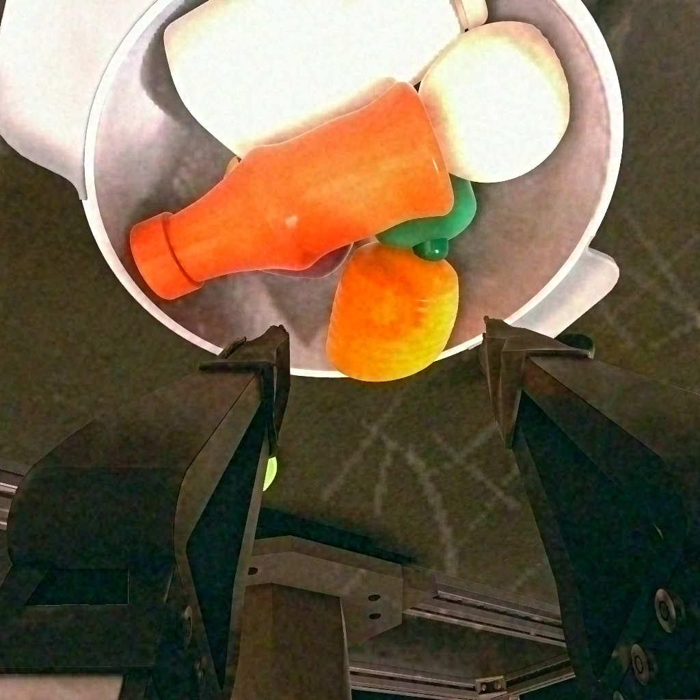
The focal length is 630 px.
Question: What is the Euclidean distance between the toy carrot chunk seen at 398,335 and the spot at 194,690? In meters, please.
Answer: Around 0.103 m, point to point.

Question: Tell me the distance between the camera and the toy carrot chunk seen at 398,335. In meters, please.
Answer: About 0.166 m.

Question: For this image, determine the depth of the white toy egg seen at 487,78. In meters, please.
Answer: It's about 0.138 m away.

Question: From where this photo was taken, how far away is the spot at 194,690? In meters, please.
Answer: Roughly 0.080 m from the viewpoint.

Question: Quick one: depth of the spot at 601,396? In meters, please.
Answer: The camera is 0.097 m from the spot at 601,396.

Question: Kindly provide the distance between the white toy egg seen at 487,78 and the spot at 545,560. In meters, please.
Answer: I'd say 0.407 m.

